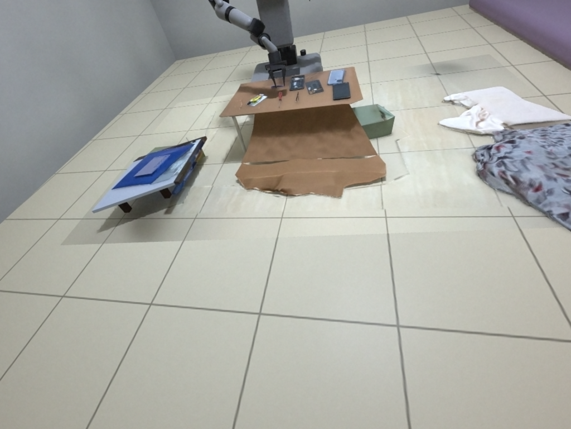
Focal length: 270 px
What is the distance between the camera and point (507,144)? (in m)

Around 1.07 m.

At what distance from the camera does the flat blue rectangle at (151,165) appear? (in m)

It's 1.32 m away.

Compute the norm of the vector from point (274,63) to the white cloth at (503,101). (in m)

Best guess: 1.12 m.

